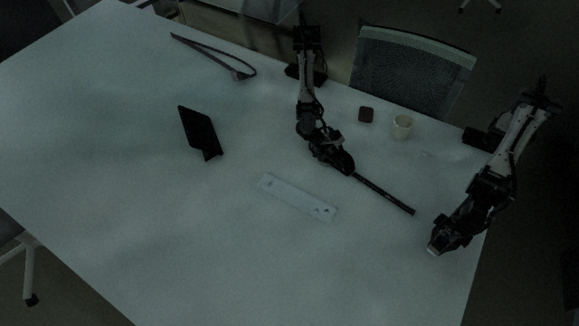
<question>Okay, the white flat strip located at (301, 197) versus the spot at (70, 82): which one's closer to the camera?</question>
<answer>the white flat strip located at (301, 197)</answer>
<question>At what distance from the camera does the white paper cup located at (407, 122) appear?</question>
<answer>around 122.2 centimetres</answer>
<question>Please report the distance between the lens and the black tablet located at (194, 130).</question>
<answer>around 118.5 centimetres</answer>
<question>What's farther from the viewpoint: the spot at (344, 231) or the spot at (53, 86)?</question>
<answer>the spot at (53, 86)</answer>
<question>What's the camera's distance to the black tape measure located at (338, 156)?</question>
<answer>around 110.0 centimetres</answer>
<question>What's the range from the camera to the spot at (336, 109)?</question>
<answer>around 134.7 centimetres</answer>
